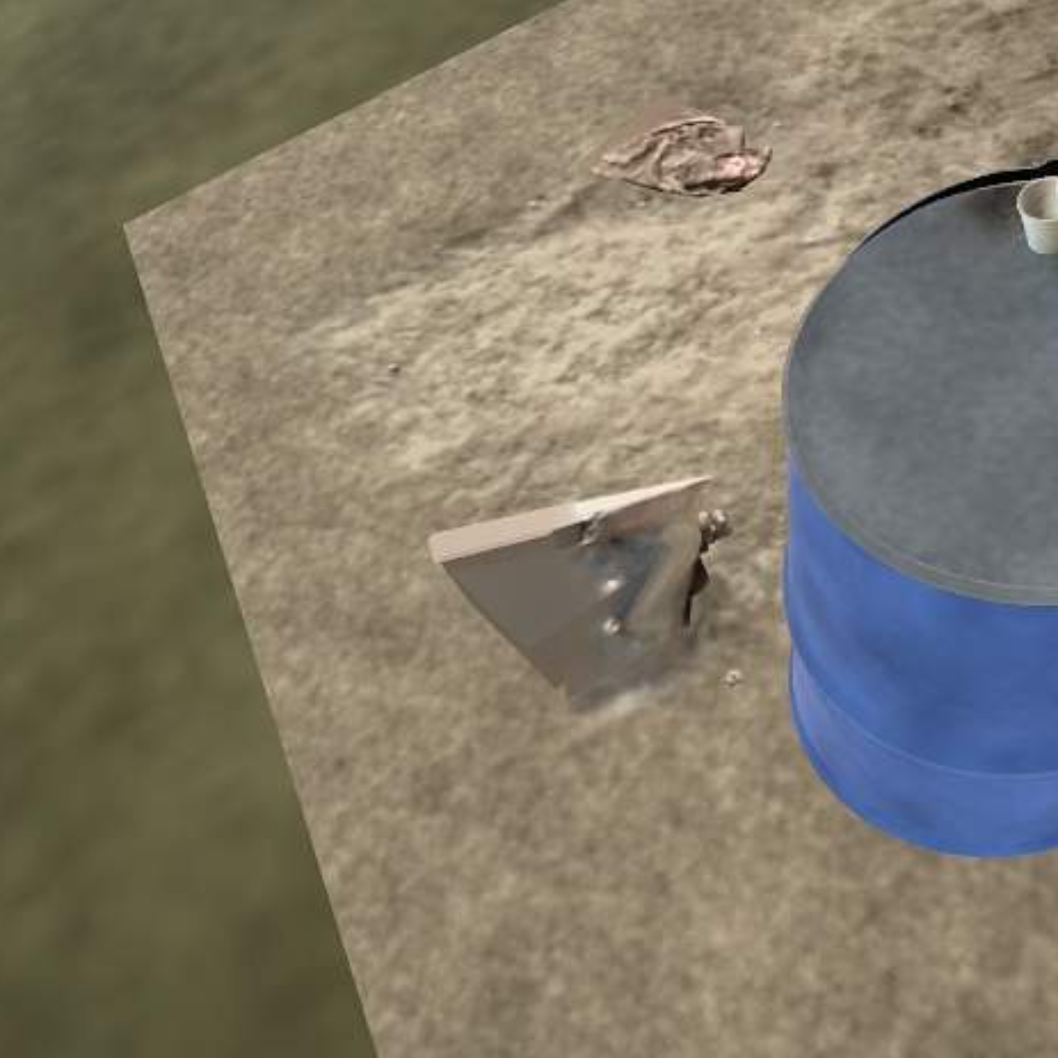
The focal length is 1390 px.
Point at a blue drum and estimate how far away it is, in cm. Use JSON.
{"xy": [924, 757], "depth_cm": 127.7}
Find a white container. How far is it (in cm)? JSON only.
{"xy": [1047, 202], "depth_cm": 119.2}
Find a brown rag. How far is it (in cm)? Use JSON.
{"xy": [707, 151], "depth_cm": 205.2}
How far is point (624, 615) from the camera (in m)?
1.633
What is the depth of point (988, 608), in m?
1.043
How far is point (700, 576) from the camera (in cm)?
166.2
